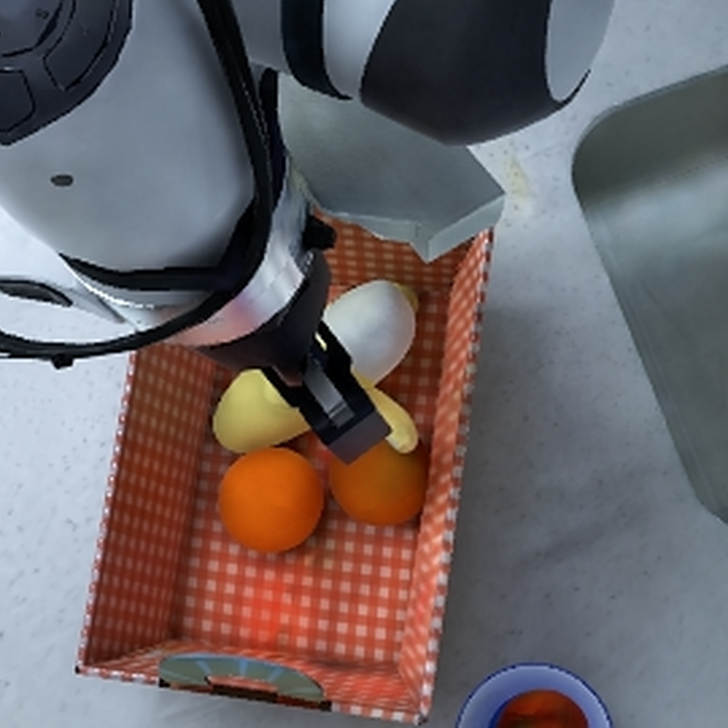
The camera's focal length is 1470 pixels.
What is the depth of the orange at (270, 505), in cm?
79.8
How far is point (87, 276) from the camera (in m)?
0.49
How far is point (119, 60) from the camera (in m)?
0.39
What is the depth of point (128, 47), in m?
0.39
